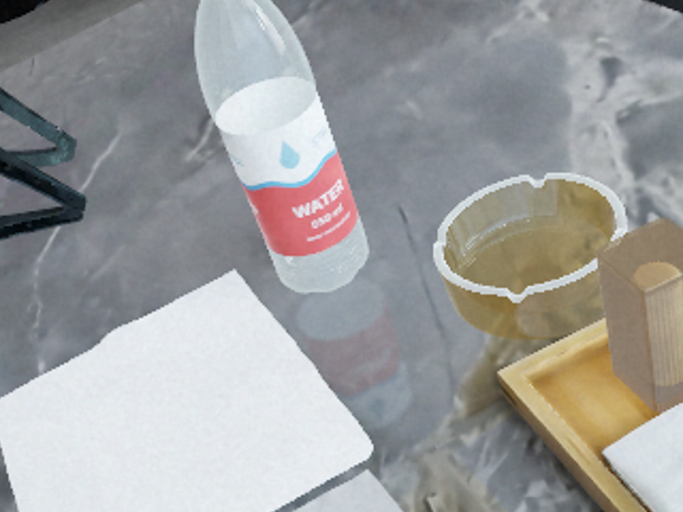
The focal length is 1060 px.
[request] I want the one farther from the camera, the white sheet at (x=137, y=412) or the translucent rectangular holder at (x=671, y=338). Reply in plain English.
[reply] For the white sheet at (x=137, y=412) versus the translucent rectangular holder at (x=671, y=338), the deeper object is the white sheet.
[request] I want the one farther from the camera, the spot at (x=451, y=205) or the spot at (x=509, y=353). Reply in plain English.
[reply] For the spot at (x=451, y=205) versus the spot at (x=509, y=353), the deeper object is the spot at (x=451, y=205).
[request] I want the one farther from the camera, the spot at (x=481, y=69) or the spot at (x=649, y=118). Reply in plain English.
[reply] For the spot at (x=481, y=69) versus the spot at (x=649, y=118), the deeper object is the spot at (x=481, y=69).
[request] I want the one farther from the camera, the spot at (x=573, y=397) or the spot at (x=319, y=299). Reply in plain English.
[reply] For the spot at (x=573, y=397) versus the spot at (x=319, y=299), the deeper object is the spot at (x=319, y=299).
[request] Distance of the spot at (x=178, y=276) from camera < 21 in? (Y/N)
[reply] N
